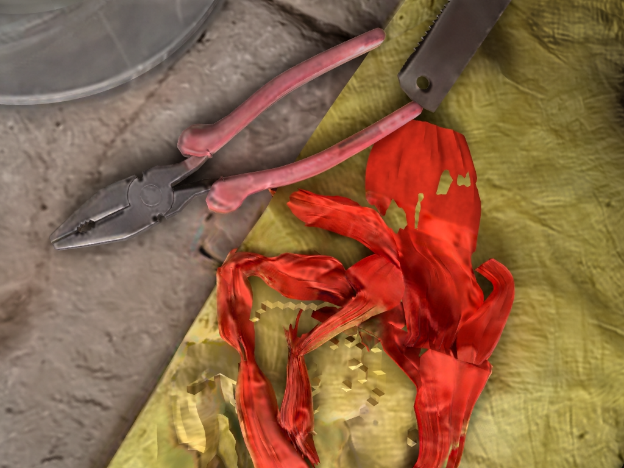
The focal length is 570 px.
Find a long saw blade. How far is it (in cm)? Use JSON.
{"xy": [468, 21], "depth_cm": 32.8}
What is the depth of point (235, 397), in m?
0.288
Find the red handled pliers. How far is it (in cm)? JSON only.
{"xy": [153, 202], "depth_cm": 29.5}
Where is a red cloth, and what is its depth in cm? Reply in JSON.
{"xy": [421, 276], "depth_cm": 30.2}
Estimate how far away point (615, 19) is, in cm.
35.1
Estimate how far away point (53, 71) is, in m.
0.289
